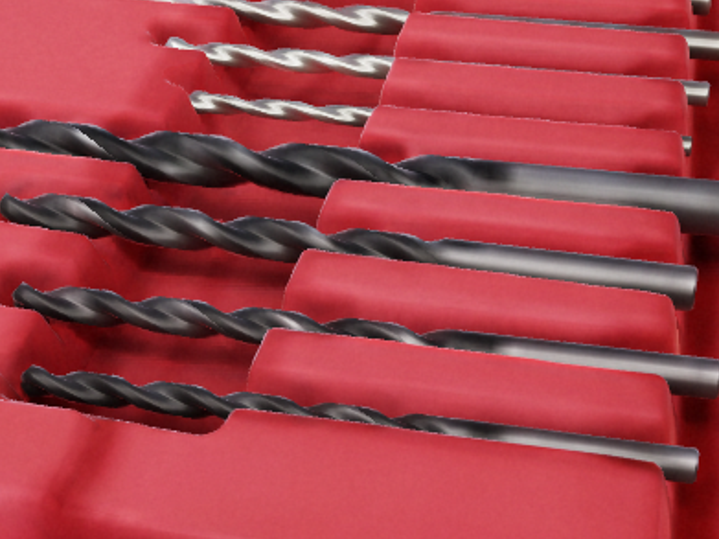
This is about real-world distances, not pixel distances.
direct distance point (x=662, y=0)–point (x=265, y=111) - 60 mm.
further back: point (x=662, y=0) or point (x=547, y=140) - Point (x=662, y=0).
camera proximity point (x=94, y=315) vs point (x=146, y=103) - Point (x=94, y=315).
camera range to point (x=124, y=160) - 160 mm.
lens-to-point (x=265, y=111) distance - 172 mm.
